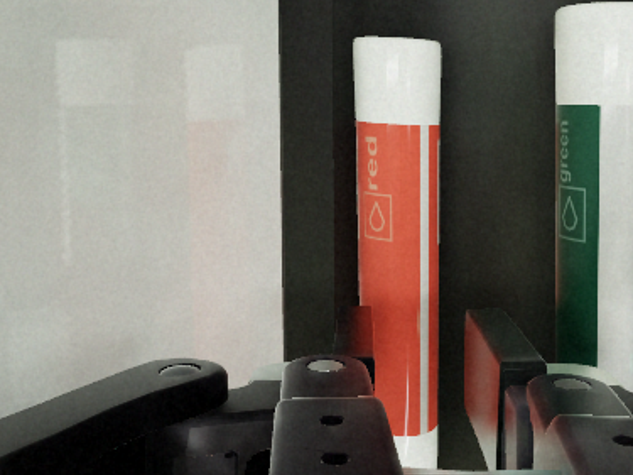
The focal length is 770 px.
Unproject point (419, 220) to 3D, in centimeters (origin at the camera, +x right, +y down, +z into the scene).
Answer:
(2.1, -0.3, 15.3)

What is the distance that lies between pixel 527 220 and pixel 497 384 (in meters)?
0.048

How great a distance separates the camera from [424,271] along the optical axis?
155 mm

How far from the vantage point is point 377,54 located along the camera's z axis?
14.9 cm

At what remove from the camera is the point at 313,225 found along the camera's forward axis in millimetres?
165

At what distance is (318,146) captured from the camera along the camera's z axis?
0.162 meters

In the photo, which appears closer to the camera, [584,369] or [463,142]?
[584,369]

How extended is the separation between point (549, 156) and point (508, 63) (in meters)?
0.020

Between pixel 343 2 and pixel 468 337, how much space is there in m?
0.072

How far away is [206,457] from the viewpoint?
0.332 feet

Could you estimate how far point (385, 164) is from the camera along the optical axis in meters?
0.152

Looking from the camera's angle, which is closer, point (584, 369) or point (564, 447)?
point (564, 447)

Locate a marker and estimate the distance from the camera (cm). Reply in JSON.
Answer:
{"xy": [593, 212], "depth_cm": 12.8}

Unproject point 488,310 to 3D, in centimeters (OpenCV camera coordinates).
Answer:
(3.3, 1.4, 14.7)

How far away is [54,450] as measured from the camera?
8.3 cm

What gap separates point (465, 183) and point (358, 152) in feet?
0.079

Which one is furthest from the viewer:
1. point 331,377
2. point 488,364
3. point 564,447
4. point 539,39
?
point 539,39

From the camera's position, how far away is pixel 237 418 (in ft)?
0.330
